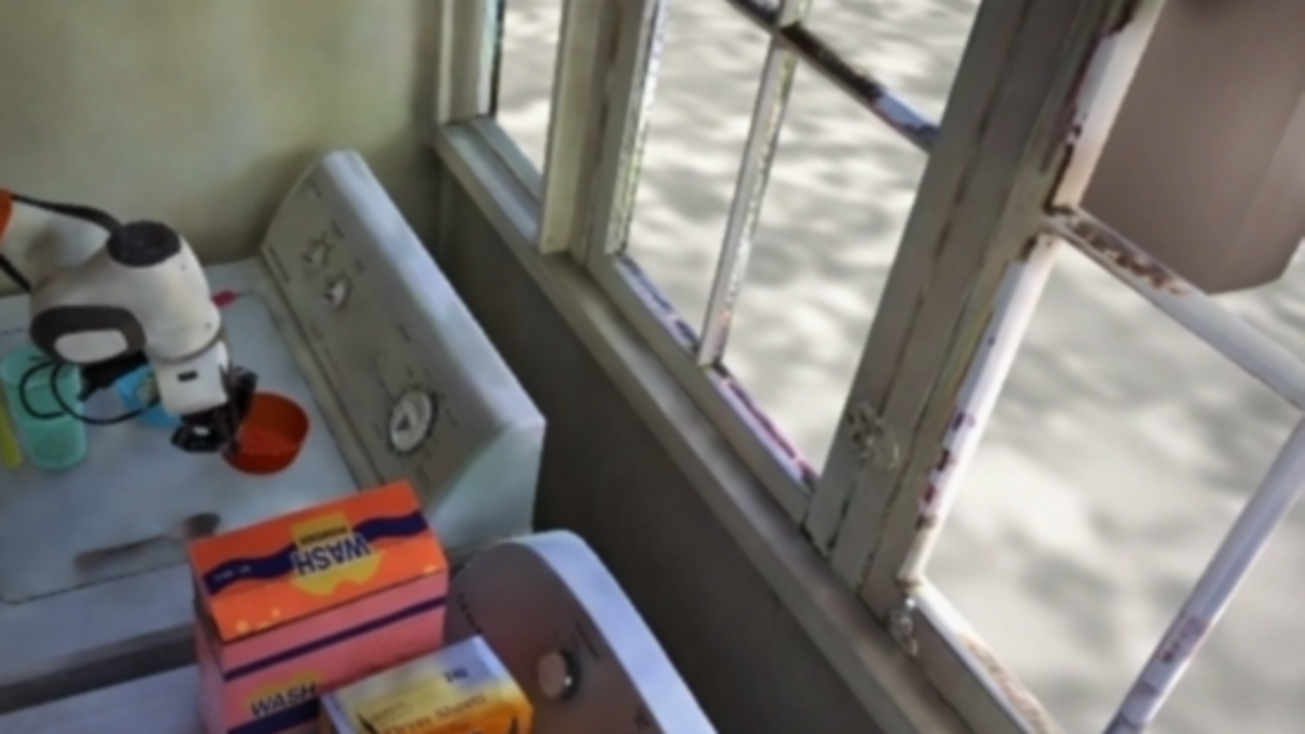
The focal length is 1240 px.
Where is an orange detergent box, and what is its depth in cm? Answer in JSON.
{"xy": [259, 593], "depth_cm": 112.4}
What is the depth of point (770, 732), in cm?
144.6
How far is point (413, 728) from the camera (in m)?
1.150
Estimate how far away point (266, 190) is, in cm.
195.0
